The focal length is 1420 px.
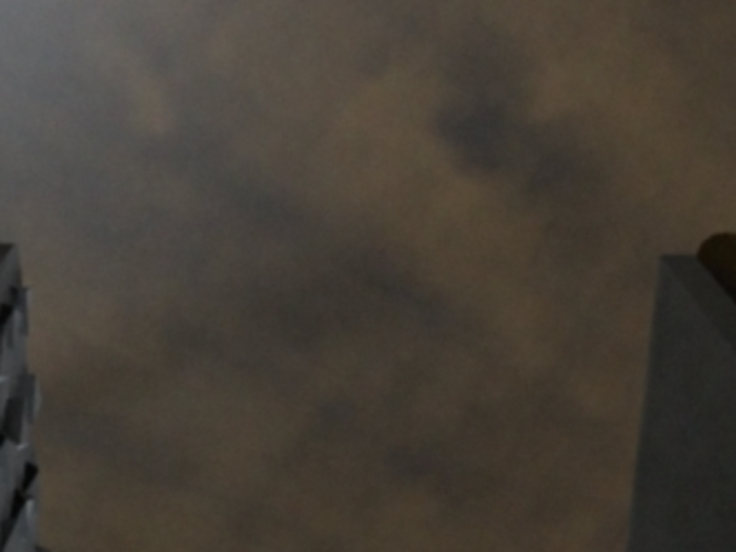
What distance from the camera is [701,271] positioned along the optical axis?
83 mm

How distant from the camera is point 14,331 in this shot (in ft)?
0.263

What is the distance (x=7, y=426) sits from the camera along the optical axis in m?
0.080

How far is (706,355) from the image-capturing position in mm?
76

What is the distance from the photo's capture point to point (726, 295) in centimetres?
7.9

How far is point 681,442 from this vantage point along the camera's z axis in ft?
0.261

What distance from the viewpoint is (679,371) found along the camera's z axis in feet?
0.265

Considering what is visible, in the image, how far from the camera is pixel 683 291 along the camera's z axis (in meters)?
0.080

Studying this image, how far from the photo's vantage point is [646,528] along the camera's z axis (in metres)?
0.087
